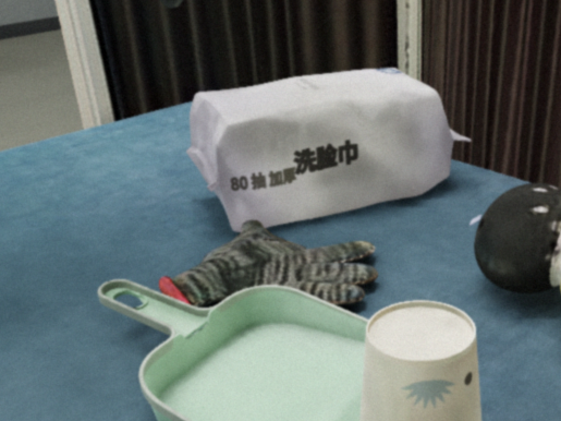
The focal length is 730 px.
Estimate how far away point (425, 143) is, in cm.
66.3
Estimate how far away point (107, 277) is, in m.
0.572
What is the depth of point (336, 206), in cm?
65.3
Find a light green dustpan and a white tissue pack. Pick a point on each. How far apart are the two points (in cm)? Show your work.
Light green dustpan: at (248, 386), depth ≈ 44.2 cm
White tissue pack: at (303, 156), depth ≈ 61.5 cm
Gap in the image plane ≈ 17.6 cm
Depth gap = 61.5 - 44.2 = 17.3 cm
Total distance = √(gap in the image plane² + depth gap²) = √(17.6² + 17.3²) = 24.7 cm
